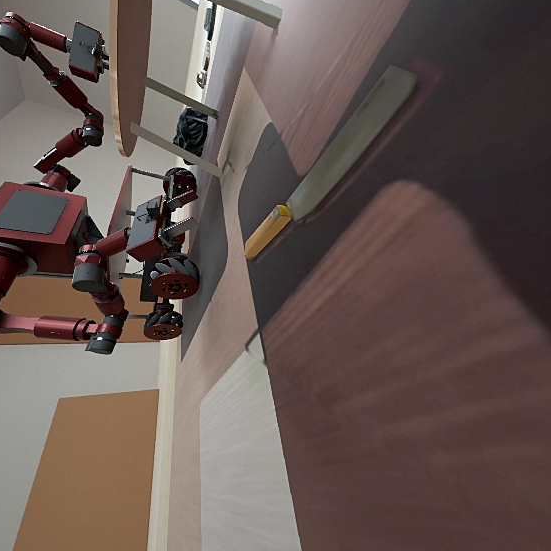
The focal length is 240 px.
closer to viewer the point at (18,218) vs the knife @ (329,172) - The knife @ (329,172).
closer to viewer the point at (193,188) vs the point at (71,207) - The point at (71,207).
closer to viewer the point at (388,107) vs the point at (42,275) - The point at (388,107).
